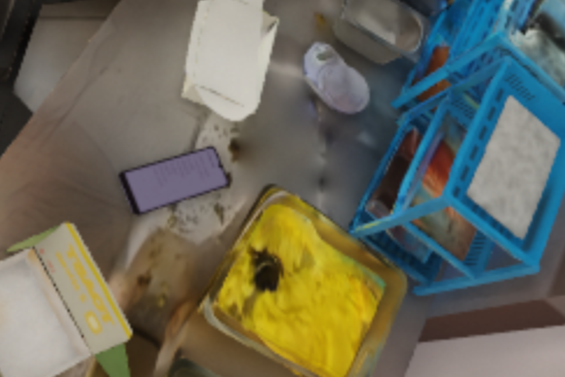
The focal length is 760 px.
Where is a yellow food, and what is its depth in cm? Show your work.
Pixel: (340, 303)
Opposite edges: (274, 343), (332, 247)
Size in pixels = √((332 − 274)² + (343 − 247)²) = 112 px
Actual size ≈ 19.4 cm
Depth = focal length × actual size / size in pixels = 760 × 19.4 / 112 = 131.6 cm
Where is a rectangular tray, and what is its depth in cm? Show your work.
Pixel: (394, 299)
Opposite edges: (276, 360), (346, 230)
Size in pixels = √((346 − 276)² + (360 − 230)²) = 148 px
Actual size ≈ 24.9 cm
Depth = focal length × actual size / size in pixels = 760 × 24.9 / 148 = 127.9 cm
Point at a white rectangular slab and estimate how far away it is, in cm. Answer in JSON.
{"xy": [521, 164], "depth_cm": 120.5}
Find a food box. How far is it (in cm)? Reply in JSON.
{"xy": [15, 313], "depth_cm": 105.5}
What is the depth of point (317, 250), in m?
1.293
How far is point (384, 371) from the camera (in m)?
1.347
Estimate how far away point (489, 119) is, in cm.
122.6
